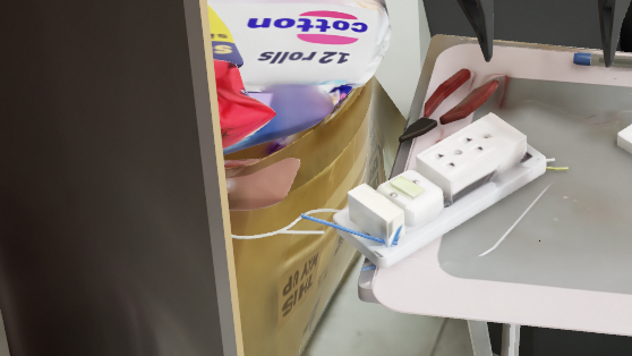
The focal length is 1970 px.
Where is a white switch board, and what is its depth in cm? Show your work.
Position in the image: (486, 152)
Opposite edges: (415, 157), (453, 227)
Size in pixels = sqrt((453 - 415)**2 + (227 - 157)**2) = 80 px
True size ~ 7.4 cm
Depth = focal length * true size / size in pixels = 1970 * 7.4 / 80 = 182.2 cm
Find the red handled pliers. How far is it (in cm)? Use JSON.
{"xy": [459, 81], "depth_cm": 193.5}
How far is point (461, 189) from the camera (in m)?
1.784
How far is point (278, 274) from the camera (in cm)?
224.2
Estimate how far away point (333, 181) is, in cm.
222.3
